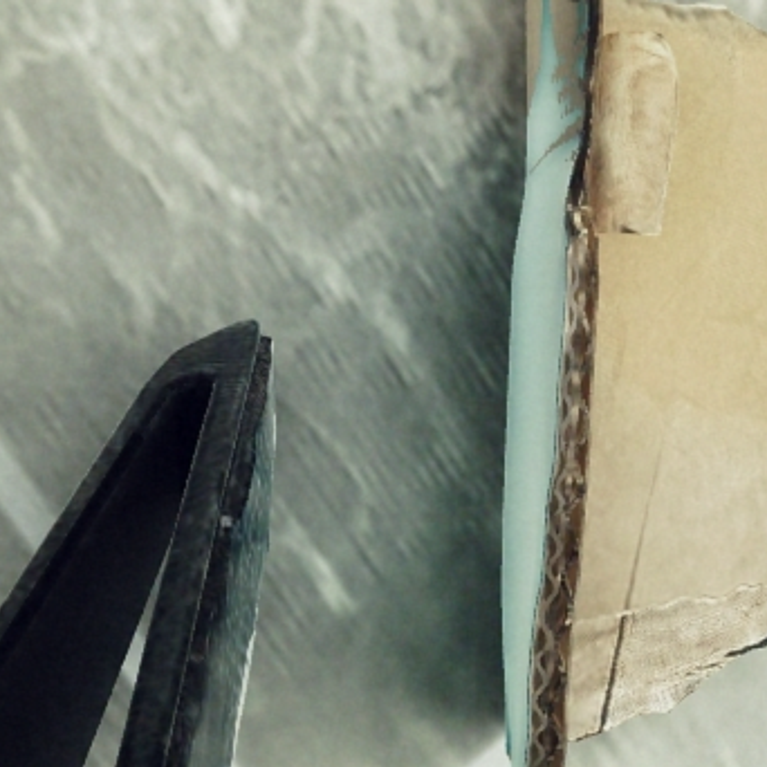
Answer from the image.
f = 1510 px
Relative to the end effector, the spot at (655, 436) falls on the right.
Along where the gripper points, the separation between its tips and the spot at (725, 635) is 0.026m.
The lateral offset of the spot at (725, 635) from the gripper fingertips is 0.027m right.
